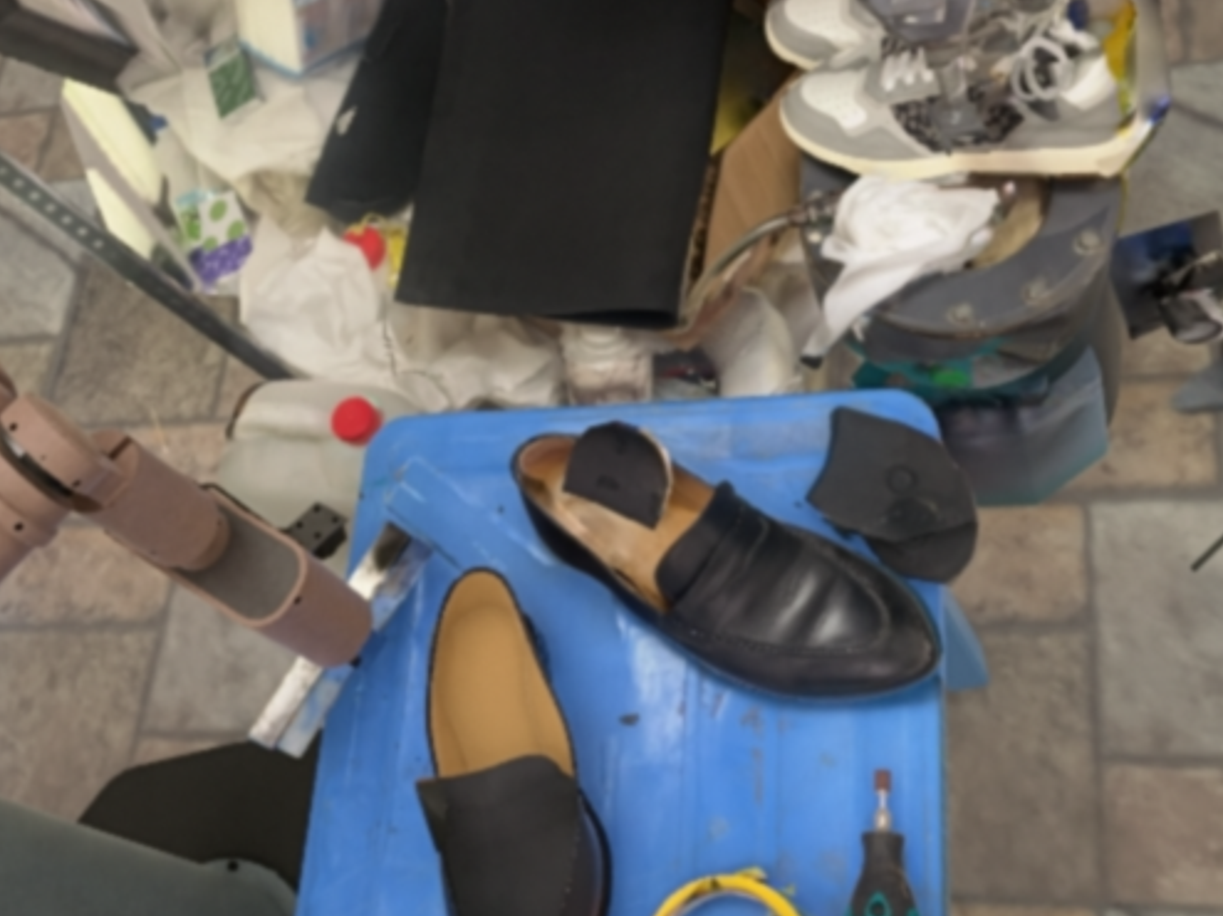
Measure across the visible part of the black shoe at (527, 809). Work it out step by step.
Actual size: about 10.4 cm
Edge pixels: (431, 832), (586, 796)
Size in pixels = sqrt((586 - 431)^2 + (832 - 796)^2) = 159 px
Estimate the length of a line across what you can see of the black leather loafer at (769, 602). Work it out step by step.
Actual size: about 29.4 cm
Edge pixels: (510, 460), (916, 683)
Size in pixels = sqrt((916 - 510)^2 + (683 - 460)^2) = 463 px
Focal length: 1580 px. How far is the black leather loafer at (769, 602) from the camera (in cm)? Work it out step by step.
Depth = focal length * actual size / size in pixels = 1580 * 29.4 / 463 = 100.3 cm
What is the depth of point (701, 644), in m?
0.983
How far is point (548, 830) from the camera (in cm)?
94.4
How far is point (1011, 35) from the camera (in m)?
1.180
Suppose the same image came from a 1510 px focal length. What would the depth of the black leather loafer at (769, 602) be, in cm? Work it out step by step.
Depth = focal length * actual size / size in pixels = 1510 * 29.4 / 463 = 95.9 cm
